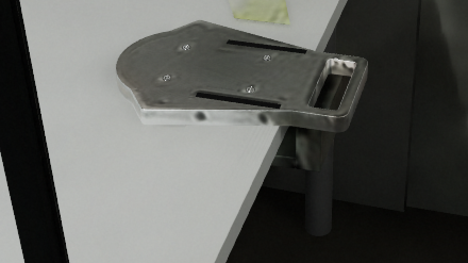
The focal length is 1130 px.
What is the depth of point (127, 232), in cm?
108.4
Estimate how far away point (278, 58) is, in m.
1.283
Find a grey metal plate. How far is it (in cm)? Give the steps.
Location: (268, 82)
Edges: (116, 67), (350, 122)
Size in the image = √((350 - 116)² + (122 - 67)²) = 240 px
Actual size ≈ 27.7 cm
Distance = focal length × actual size / size in the image = 1130 × 27.7 / 240 = 130.4 cm
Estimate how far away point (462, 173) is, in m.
2.012
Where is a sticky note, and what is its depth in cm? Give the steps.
Location: (264, 2)
Edges: (229, 6), (286, 6)
Size in the image = 286 - 229 = 57 px
Actual size ≈ 7.1 cm
Distance = focal length × actual size / size in the image = 1130 × 7.1 / 57 = 140.8 cm
